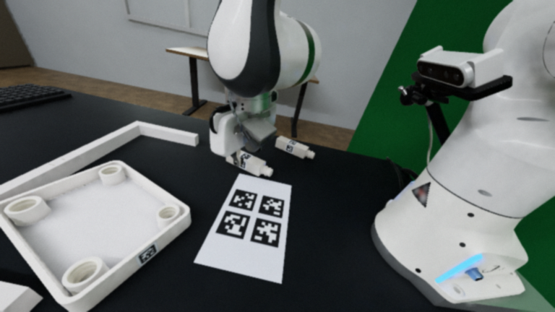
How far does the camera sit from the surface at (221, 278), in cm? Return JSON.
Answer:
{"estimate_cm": 24.7}
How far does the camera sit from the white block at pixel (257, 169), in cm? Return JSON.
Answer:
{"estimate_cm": 42.6}
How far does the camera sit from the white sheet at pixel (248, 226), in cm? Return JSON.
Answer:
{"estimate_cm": 32.0}
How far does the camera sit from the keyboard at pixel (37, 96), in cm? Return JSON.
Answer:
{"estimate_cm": 51.9}
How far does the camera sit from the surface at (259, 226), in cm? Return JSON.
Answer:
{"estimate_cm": 32.4}
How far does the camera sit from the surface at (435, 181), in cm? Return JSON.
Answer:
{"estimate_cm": 25.1}
